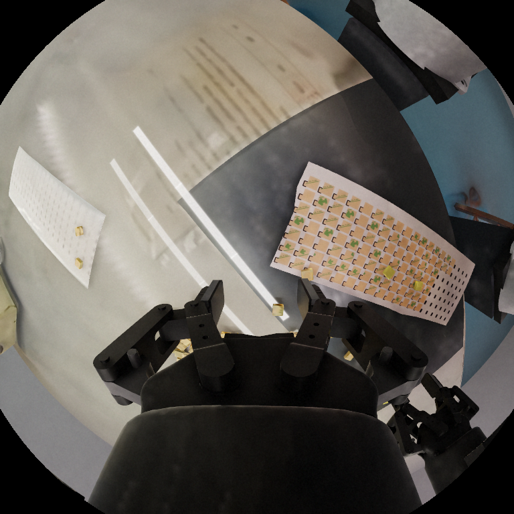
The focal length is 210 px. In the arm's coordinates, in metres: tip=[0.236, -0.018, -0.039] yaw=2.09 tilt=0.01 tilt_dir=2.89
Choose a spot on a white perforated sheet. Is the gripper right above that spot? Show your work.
White perforated sheet: pixel (51, 209)
Going straight down, the gripper lands at: (260, 274)
Error right in the picture ≈ -0.277 m
Error up in the picture ≈ 0.089 m
Picture right, in the arm's axes = (cos(yaw), sin(yaw)) = (cos(2.09), sin(2.09)) = (-0.496, 0.868)
Picture up, in the arm's axes = (-sin(yaw), cos(yaw)) = (-0.868, -0.496)
Move = error right · picture right + error up · picture up = -0.277 · (-0.496, 0.868) + 0.089 · (-0.868, -0.496) = (0.060, -0.285) m
New position = tip + move = (0.236, -0.018) + (0.060, -0.285) = (0.296, -0.303) m
Length of the move = √(0.060² + (-0.285)²) = 0.291 m
Lined up (within 0.02 m)? 0.291 ≥ 0.02, so no
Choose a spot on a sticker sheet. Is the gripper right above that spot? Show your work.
Sticker sheet: pixel (353, 258)
Going straight down, the gripper lands at: (260, 274)
Error right in the picture ≈ 0.089 m
Error up in the picture ≈ 0.013 m
Picture right, in the arm's axes = (cos(yaw), sin(yaw)) = (cos(2.09), sin(2.09)) = (-0.496, 0.868)
Picture up, in the arm's axes = (-sin(yaw), cos(yaw)) = (-0.868, -0.496)
Move = error right · picture right + error up · picture up = 0.089 · (-0.496, 0.868) + 0.013 · (-0.868, -0.496) = (-0.055, 0.071) m
New position = tip + move = (0.236, -0.018) + (-0.055, 0.071) = (0.181, 0.053) m
Length of the move = √((-0.055)² + 0.071²) = 0.090 m
Lined up (within 0.02 m)? 0.090 ≥ 0.02, so no
